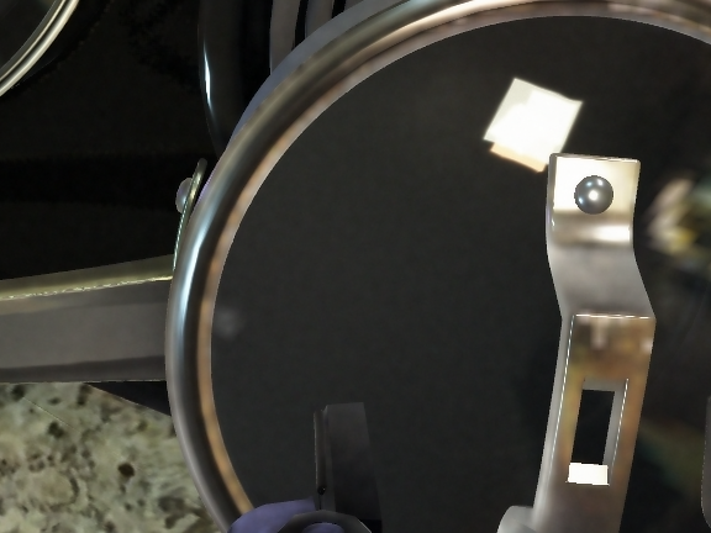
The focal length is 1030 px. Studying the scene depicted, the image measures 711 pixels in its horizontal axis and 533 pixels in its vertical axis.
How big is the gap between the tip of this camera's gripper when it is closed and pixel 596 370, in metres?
0.039

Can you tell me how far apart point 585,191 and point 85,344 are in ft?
0.411

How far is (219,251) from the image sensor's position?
22.7cm

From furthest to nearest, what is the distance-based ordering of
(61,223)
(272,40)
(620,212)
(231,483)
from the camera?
(61,223) > (272,40) > (231,483) > (620,212)

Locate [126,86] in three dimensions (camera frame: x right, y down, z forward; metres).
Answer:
(-0.076, -0.060, 0.339)

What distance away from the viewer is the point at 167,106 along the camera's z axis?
1.121 feet

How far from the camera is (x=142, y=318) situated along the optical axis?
0.254 meters

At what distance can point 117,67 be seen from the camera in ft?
1.106

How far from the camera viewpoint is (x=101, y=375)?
0.255m

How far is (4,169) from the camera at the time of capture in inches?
13.52

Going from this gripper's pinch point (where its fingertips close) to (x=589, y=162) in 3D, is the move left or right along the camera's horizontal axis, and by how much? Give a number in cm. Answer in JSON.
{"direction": "right", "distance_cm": 2.2}

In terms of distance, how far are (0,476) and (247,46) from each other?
22.0cm

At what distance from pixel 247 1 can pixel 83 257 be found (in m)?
0.104

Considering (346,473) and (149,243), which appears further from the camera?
(149,243)

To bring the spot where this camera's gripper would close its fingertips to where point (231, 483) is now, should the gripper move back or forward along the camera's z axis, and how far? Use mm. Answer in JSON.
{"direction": "forward", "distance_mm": 76}

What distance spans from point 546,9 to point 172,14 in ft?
0.513

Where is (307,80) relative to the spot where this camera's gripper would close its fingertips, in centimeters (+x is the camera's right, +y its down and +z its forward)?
(-3.8, -6.9, 5.1)

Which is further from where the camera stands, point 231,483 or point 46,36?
point 46,36

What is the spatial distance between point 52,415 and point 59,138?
0.455ft

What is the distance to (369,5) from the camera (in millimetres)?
286

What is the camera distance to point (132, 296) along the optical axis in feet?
0.824

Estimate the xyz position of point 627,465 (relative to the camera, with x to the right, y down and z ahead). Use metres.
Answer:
(0.054, 0.039, 0.205)

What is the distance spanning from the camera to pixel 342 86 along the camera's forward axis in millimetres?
219

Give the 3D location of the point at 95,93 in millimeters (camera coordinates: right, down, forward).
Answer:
(-86, -58, 339)

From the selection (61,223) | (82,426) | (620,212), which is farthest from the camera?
(82,426)

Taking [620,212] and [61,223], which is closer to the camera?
[620,212]

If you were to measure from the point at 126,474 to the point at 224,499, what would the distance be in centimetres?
20.8
